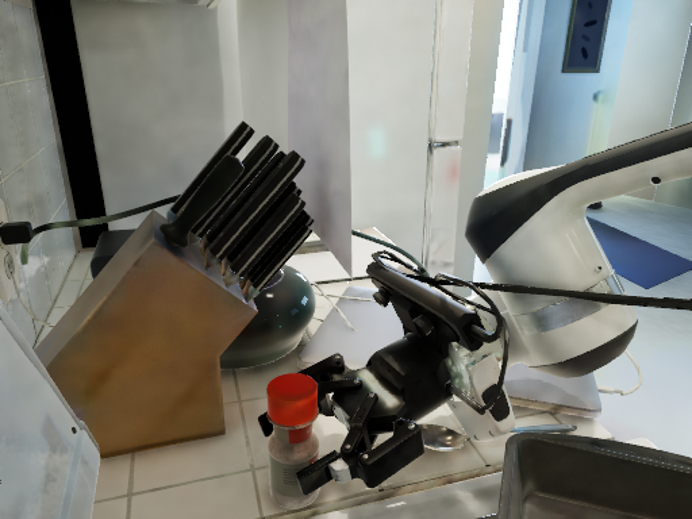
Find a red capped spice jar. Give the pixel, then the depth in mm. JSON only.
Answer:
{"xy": [299, 443], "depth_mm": 457}

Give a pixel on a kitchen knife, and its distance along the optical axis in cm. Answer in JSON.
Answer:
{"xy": [242, 262], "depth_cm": 52.4}

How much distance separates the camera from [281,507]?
480mm

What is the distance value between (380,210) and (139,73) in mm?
568

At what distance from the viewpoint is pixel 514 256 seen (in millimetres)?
453

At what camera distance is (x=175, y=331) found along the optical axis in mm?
513

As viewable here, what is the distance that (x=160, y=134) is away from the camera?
3.431 feet

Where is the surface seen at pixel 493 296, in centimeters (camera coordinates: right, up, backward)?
(14.7, -3.7, -53.6)

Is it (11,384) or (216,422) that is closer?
(11,384)

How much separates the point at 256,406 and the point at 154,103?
26.31 inches

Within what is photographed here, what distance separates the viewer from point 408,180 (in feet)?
4.06

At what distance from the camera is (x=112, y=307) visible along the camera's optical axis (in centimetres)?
48.6

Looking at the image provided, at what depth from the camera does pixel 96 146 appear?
40.19 inches

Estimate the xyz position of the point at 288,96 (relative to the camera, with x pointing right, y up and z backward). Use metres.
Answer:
(-0.070, 0.198, -0.659)

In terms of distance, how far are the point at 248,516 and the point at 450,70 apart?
1.01m

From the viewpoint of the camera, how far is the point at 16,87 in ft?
2.54

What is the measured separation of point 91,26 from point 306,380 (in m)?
0.82

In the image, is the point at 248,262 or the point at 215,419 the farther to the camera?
the point at 215,419

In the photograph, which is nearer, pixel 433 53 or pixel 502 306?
pixel 502 306
